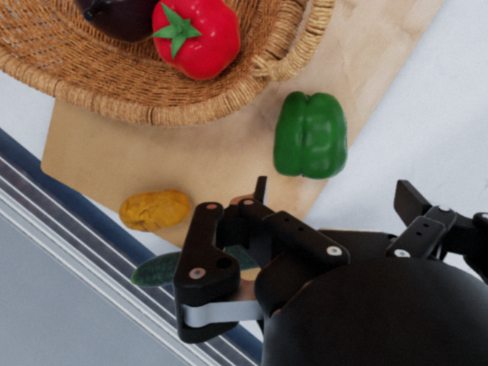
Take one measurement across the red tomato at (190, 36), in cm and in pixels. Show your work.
Actual span ≈ 7.6 cm
Edges: (165, 61), (225, 2)
Span in the image = √((225 − 165)² + (61 − 2)²) = 84 px
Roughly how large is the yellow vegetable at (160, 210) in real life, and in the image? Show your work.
Actual span ≈ 8.7 cm
Edges: (118, 215), (191, 207)
Span in the image = √((191 − 118)² + (215 − 207)²) = 73 px
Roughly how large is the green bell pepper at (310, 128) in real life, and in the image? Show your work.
Actual span ≈ 7.9 cm
Edges: (308, 178), (313, 93)
Span in the image = √((313 − 308)² + (178 − 93)²) = 85 px
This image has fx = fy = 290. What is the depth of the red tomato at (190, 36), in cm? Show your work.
Distance = focal length × actual span / span in the image = 290 × 7.6 / 84 = 26.2 cm
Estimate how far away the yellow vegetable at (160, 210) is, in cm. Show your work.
Distance = focal length × actual span / span in the image = 290 × 8.7 / 73 = 34.6 cm
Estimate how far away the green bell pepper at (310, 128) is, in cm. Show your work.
Distance = focal length × actual span / span in the image = 290 × 7.9 / 85 = 27.0 cm
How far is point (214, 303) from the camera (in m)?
0.102
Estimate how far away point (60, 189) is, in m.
0.662
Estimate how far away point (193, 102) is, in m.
0.281
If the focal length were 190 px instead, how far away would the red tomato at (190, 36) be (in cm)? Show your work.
Distance = focal length × actual span / span in the image = 190 × 7.6 / 84 = 17.2 cm
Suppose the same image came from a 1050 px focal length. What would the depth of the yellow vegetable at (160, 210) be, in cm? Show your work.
Distance = focal length × actual span / span in the image = 1050 × 8.7 / 73 = 125.1 cm
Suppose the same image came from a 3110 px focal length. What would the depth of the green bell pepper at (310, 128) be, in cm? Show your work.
Distance = focal length × actual span / span in the image = 3110 × 7.9 / 85 = 289.0 cm
